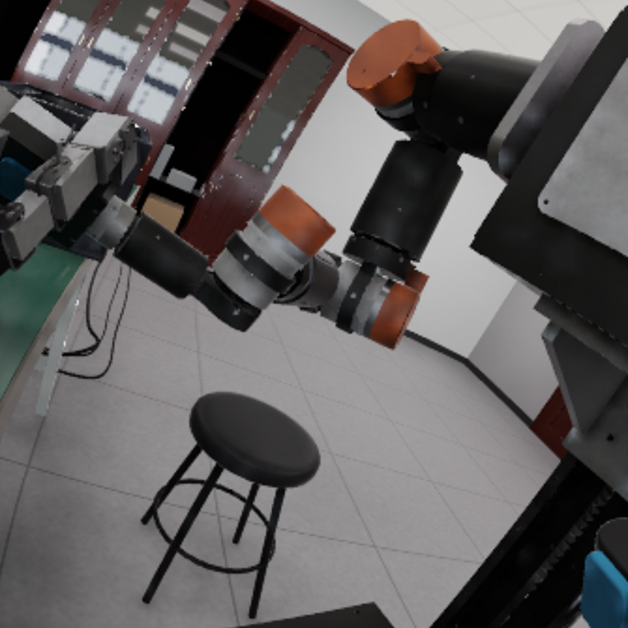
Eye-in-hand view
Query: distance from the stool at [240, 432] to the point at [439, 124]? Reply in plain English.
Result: From the stool at [240, 432] to the point at [439, 124] it is 76.2 cm.
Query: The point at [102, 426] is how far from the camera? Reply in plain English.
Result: The estimated depth of the point at [102, 426] from the camera is 165.5 cm.
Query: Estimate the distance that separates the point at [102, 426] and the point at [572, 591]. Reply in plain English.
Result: The point at [572, 591] lies at a distance from the point at [102, 426] of about 153.8 cm.
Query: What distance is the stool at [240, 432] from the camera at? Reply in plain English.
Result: The distance between the lens and the stool at [240, 432] is 109.4 cm.
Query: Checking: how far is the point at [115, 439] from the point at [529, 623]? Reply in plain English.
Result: The distance separating the point at [115, 439] and the point at [529, 623] is roughly 143.0 cm.
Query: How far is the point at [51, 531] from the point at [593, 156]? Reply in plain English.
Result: Taking depth into account, the point at [51, 531] and the point at [593, 156] are 133.9 cm apart.
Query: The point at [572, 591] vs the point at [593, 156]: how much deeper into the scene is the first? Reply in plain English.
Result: The distance from the camera to the point at [572, 591] minus the distance to the point at [593, 156] comes out to 16.3 cm.
